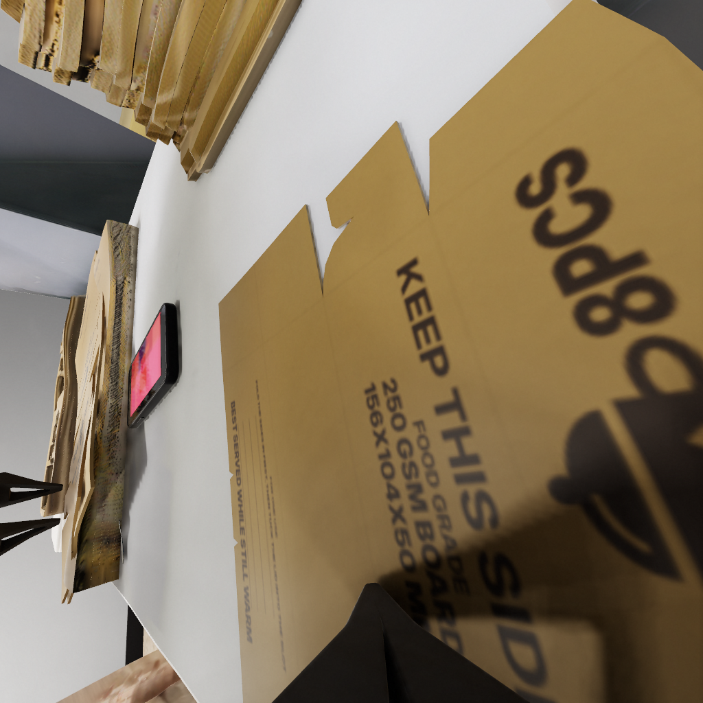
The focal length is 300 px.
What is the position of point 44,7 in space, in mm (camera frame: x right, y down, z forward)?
(-188, -211, 185)

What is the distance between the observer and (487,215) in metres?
0.079

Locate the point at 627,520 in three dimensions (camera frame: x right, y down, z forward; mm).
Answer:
(51, 31, 55)

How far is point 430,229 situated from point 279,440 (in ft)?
0.354

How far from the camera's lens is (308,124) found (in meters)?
0.150

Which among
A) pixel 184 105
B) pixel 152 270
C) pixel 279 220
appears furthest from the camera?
pixel 152 270

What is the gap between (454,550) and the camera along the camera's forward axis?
0.077m

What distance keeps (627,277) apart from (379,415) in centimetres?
7.0

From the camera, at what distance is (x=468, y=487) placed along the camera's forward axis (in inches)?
3.00

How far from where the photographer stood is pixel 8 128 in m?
0.566

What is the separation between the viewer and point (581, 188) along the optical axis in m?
0.065

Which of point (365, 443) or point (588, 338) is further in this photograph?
point (365, 443)

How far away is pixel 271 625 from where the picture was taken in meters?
0.131

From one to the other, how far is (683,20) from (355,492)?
1.083 m

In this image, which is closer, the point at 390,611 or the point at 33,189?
the point at 390,611

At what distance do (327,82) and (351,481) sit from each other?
0.176 metres

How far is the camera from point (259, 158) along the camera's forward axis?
0.187 metres
